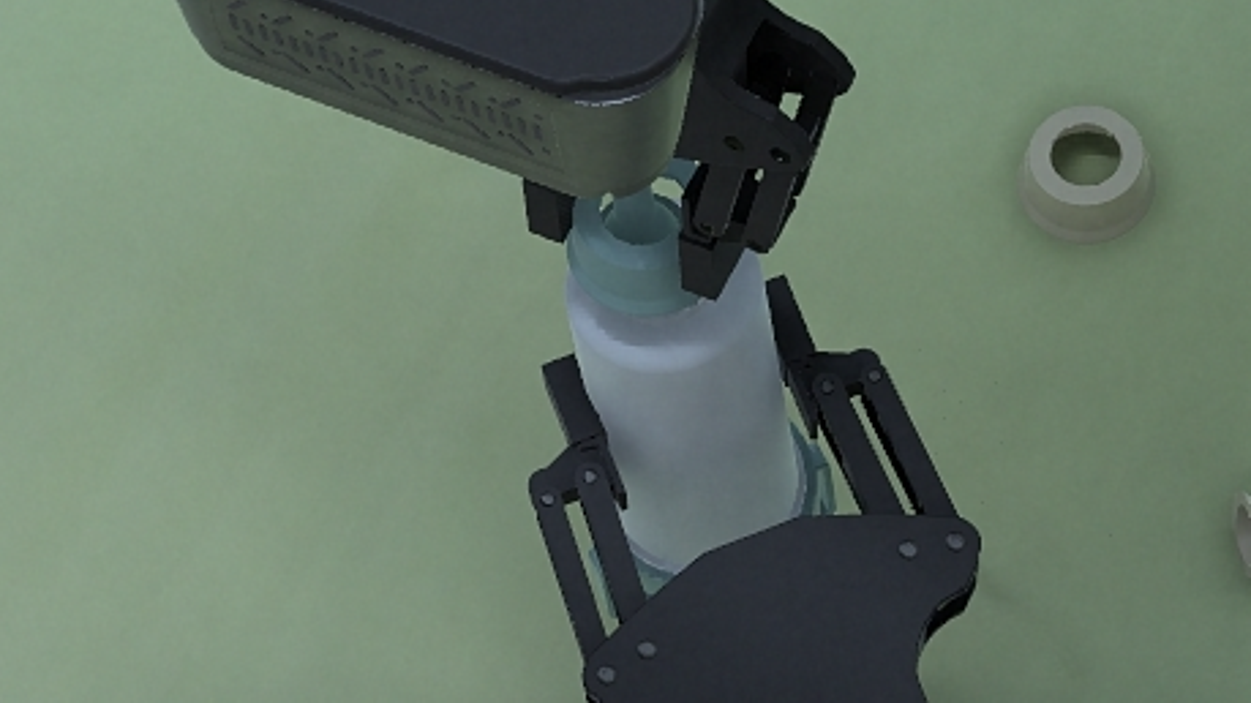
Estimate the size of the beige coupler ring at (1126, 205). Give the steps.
True size ≈ 3.6 cm
Edge pixels: (1016, 175), (1155, 175)
Size in the image = 1155 − 1016 = 139 px
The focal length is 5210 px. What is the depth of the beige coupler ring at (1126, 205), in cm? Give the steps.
Distance = focal length × true size ÷ size in the image = 5210 × 3.6 ÷ 139 = 134.9 cm
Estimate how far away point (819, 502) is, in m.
1.19
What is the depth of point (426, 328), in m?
1.35
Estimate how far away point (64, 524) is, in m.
1.34
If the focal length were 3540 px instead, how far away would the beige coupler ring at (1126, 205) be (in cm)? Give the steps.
Distance = focal length × true size ÷ size in the image = 3540 × 3.6 ÷ 139 = 91.7 cm
